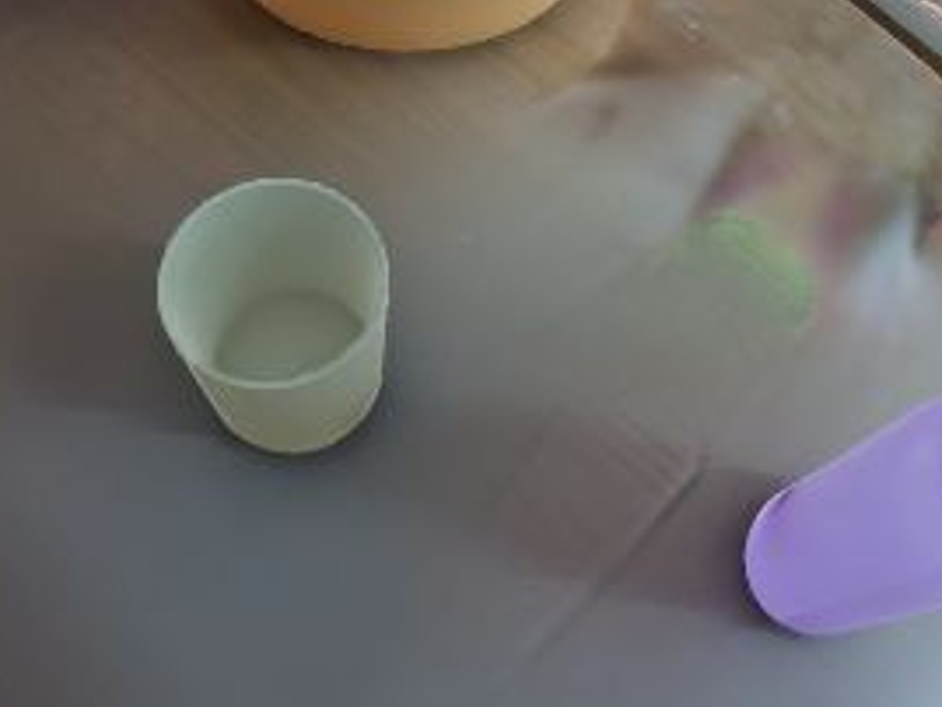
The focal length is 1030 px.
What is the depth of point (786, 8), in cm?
52.3
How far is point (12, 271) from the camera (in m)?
0.439
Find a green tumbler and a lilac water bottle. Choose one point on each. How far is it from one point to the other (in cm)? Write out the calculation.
Green tumbler: at (313, 302), depth ≈ 44.4 cm
Lilac water bottle: at (856, 526), depth ≈ 33.2 cm
Offset in the image plane ≈ 22.5 cm
Depth offset = 44.4 − 33.2 = 11.2 cm
Total distance = √(offset in the image plane² + depth offset²) = √(22.5² + 11.2²) = 25.1 cm
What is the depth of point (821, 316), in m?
0.481
